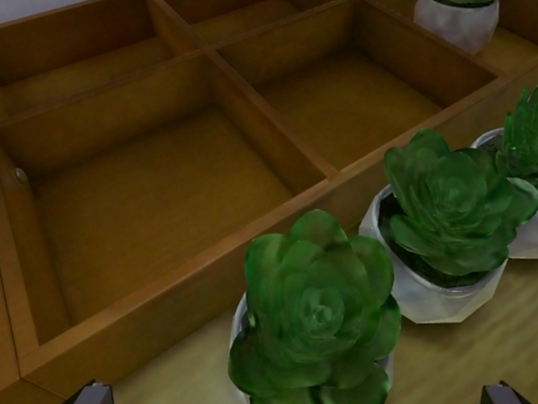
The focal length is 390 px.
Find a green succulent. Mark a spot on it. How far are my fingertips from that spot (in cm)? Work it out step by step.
Where the fingertips would meet: pixel (297, 376), depth ≈ 11.5 cm
Green succulent: pixel (319, 367), depth ≈ 12.3 cm
Ahead = object depth - fingertip depth = 12.3 - 11.5 = 0.8 cm
Right of the fingertips ≈ 0.7 cm
Down from the fingertips ≈ 0.2 cm
Straight-line distance = √(ahead² + right² + down²) = √(0.8² + 0.7² + 0.2²) = 1.1 cm
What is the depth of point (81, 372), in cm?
14.3
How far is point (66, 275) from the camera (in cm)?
19.3
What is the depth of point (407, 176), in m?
0.162
